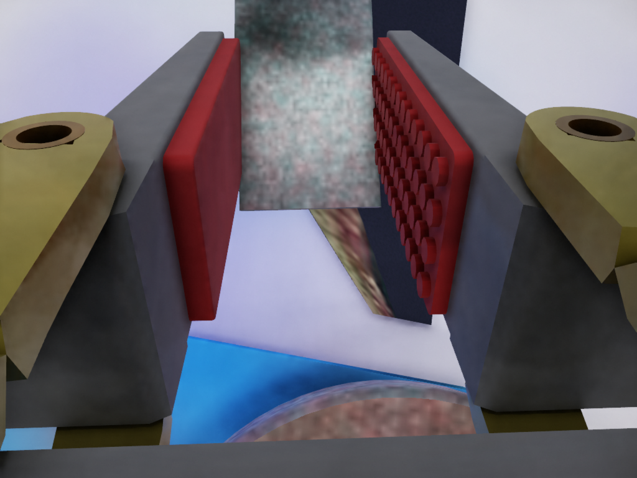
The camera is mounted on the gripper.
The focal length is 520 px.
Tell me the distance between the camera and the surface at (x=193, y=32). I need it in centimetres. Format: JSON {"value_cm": 19.3}
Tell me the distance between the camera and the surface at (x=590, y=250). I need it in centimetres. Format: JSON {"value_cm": 3.3}
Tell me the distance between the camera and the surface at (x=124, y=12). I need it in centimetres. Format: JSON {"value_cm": 19.3}
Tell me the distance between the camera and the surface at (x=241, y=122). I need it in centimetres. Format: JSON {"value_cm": 9.7}
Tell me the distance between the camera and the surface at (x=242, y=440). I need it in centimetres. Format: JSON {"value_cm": 14.6}
